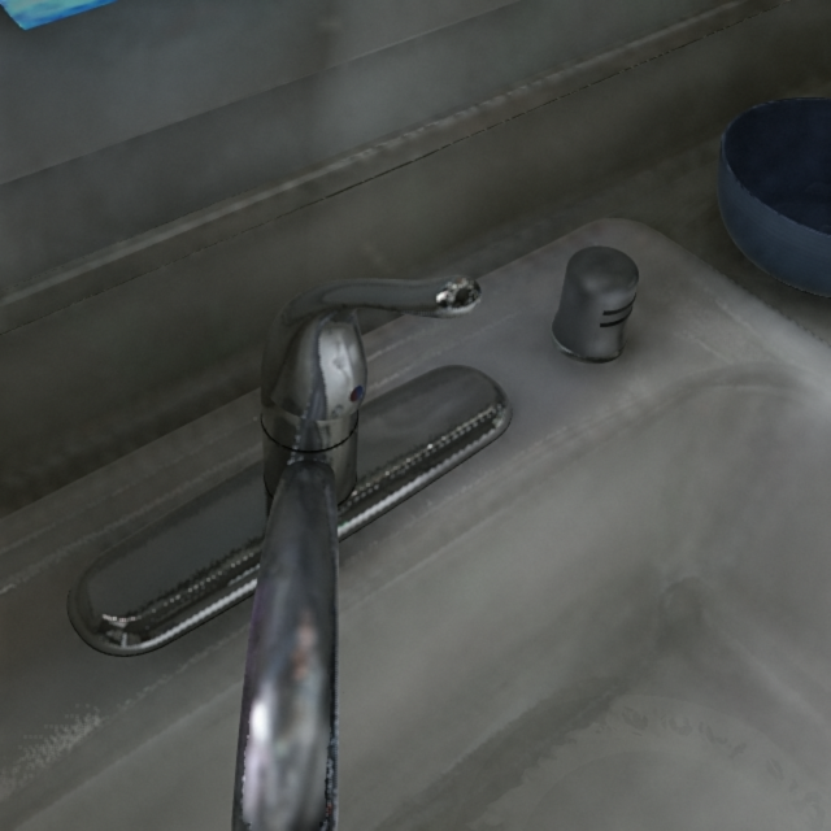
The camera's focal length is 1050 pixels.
- the faucet spout vs the faucet at <165, 597> farther: faucet
- deeper object, the air gap cap vs the faucet fixture: air gap cap
- breadth of the air gap cap (cm): 4.1
